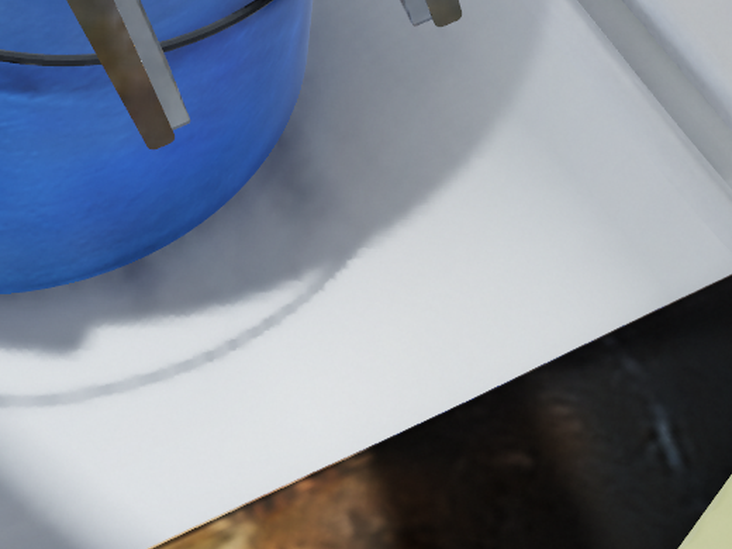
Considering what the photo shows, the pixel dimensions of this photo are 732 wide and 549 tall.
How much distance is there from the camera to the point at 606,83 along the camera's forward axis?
1.071 meters

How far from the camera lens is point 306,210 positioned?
1045 mm

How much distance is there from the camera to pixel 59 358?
1013 mm

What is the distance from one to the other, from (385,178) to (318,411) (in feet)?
0.291

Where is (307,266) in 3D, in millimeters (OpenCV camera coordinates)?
(-18, -2, 1033)

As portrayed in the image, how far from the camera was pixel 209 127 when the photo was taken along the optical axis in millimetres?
990

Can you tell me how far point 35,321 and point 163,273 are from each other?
42mm

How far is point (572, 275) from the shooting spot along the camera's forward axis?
103.0 centimetres

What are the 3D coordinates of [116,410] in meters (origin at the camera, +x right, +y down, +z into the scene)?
(-0.075, 0.041, 1.003)

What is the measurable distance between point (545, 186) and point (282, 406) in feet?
0.375

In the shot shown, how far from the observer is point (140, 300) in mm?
1026

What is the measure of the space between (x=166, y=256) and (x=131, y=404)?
0.055 m

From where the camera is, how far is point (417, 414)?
100.2cm

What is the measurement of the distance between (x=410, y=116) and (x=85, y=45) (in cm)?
17.6

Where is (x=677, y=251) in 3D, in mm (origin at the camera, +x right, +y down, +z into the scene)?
(96, -7, 1034)

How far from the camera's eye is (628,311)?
1.022 m

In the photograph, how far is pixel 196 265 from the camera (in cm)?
103.3

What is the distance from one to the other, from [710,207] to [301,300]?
131mm
